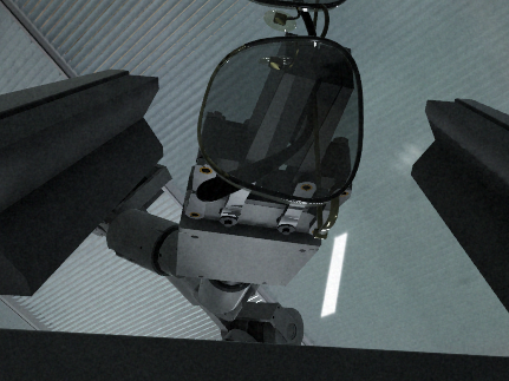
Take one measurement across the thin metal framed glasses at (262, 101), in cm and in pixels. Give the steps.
Actual size ~ 4.8 cm
Edge pixels: (203, 100), (363, 103)
Size in pixels = sqrt((363 - 203)**2 + (103 - 100)**2) = 160 px
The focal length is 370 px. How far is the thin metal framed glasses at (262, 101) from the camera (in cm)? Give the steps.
Distance from the camera = focal length * actual size / size in pixels = 370 * 4.8 / 160 = 11.1 cm
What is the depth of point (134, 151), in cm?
8.6
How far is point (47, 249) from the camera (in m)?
0.06
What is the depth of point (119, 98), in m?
0.07
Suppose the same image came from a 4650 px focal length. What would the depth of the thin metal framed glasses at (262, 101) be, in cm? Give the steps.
Distance from the camera = focal length * actual size / size in pixels = 4650 * 4.8 / 160 = 139.5 cm
